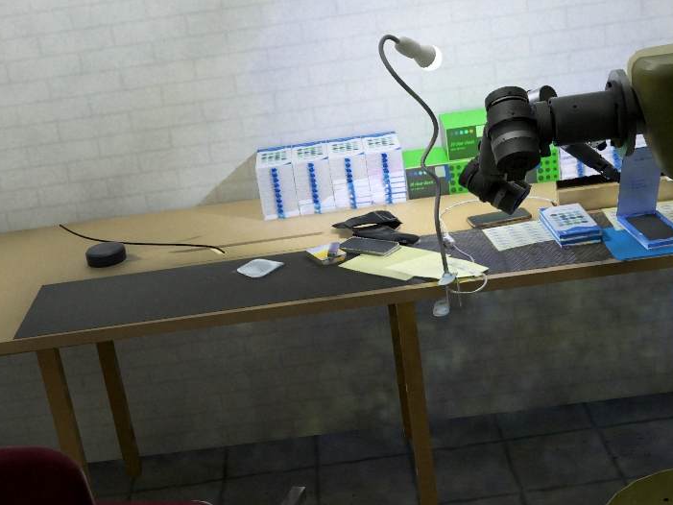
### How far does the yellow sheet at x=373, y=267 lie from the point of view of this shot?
Roughly 2.75 metres

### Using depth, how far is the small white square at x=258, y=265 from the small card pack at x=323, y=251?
Roughly 0.17 metres

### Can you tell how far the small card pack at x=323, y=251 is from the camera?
Roughly 2.86 metres

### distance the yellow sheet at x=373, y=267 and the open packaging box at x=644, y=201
Roughly 0.70 metres

